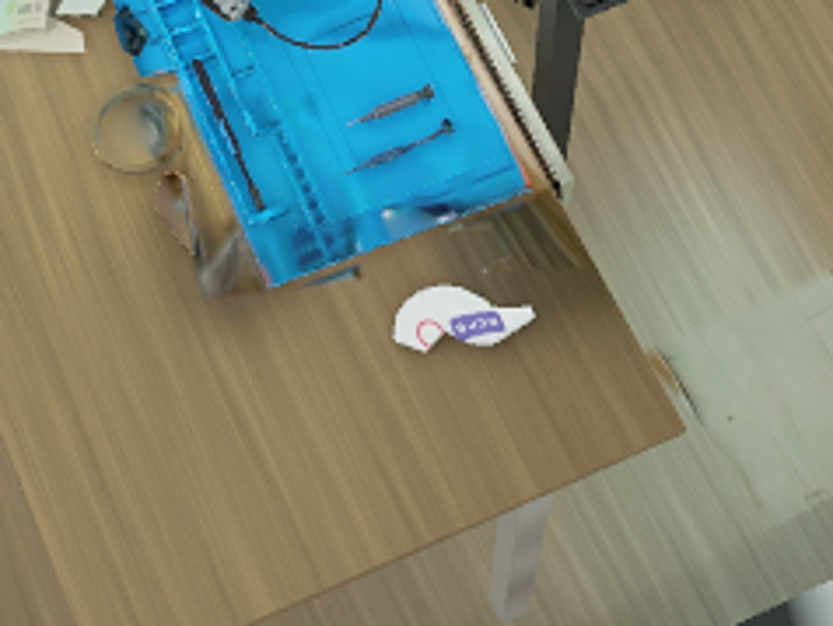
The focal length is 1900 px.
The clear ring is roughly 11cm across.
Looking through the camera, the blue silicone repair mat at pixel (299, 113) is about 209cm away.
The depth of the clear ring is 210cm.
